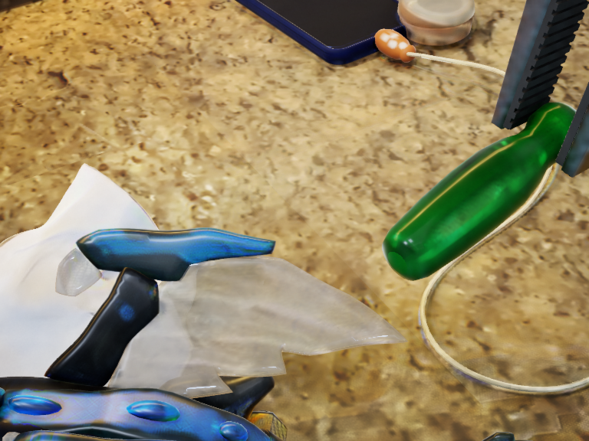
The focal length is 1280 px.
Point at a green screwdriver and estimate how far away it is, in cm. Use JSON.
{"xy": [459, 196], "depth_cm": 39.6}
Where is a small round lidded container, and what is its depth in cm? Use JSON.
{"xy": [437, 37], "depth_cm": 81.7}
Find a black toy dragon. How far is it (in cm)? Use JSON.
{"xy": [189, 330], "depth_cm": 46.2}
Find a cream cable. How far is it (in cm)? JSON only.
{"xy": [449, 359], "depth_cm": 58.4}
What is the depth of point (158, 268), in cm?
46.0
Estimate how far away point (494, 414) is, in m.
0.564
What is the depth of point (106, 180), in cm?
67.0
